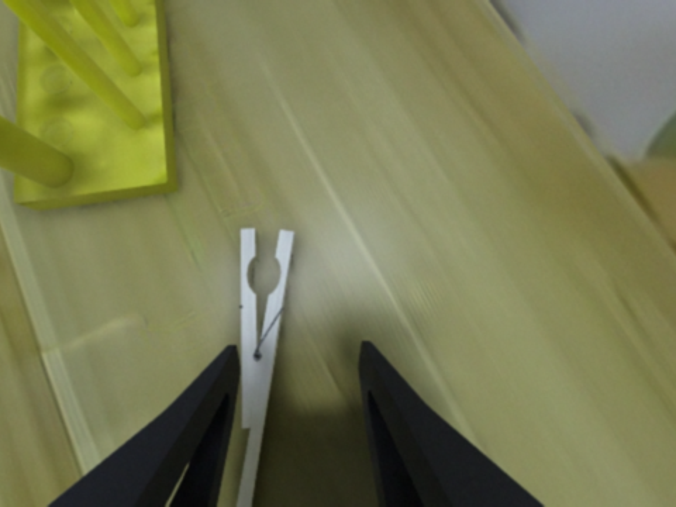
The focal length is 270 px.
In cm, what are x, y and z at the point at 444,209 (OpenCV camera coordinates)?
(5.5, -2.4, 15.6)

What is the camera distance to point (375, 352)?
0.282ft

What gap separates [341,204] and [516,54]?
0.144m

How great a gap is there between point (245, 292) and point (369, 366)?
0.230ft

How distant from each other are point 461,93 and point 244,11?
0.142 meters

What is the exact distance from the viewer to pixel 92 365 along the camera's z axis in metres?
0.118

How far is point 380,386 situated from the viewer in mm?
72

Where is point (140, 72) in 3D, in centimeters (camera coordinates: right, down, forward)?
(-10.9, -9.8, 13.3)

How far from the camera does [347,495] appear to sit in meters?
0.126

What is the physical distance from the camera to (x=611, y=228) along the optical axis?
0.166 m

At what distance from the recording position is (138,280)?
0.419ft

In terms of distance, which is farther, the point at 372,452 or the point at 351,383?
the point at 351,383

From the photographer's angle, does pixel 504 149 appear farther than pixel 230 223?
Yes

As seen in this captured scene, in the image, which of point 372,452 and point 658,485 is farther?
point 658,485

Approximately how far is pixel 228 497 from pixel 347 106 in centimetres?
21.0

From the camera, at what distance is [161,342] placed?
0.125 meters

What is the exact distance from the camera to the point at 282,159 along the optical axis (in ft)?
0.488

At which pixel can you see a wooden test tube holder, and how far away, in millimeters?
[251, 345], 121 millimeters
